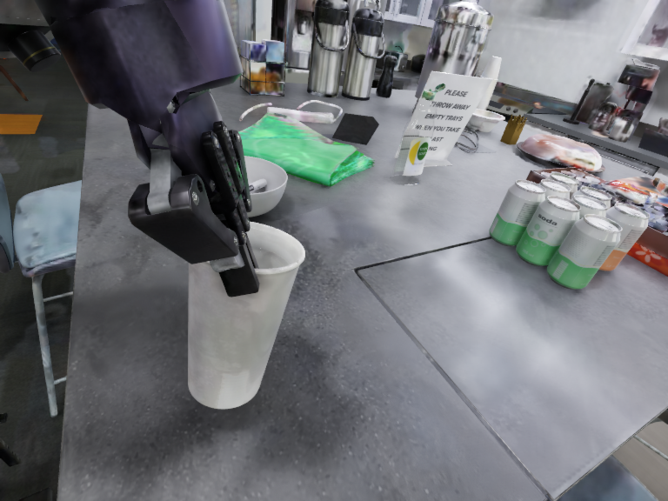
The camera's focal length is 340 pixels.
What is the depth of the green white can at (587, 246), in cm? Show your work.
Real size ≈ 13.1 cm
Opposite edges: (561, 285), (606, 218)
Size in pixels = √((606 - 561)² + (285 - 218)²) = 81 px
Distance from the camera = focal length · real size / size in pixels = 340 · 13.1 / 81 = 55.0 cm
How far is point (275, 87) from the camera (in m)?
1.46
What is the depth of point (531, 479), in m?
0.33
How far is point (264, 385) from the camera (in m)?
0.37
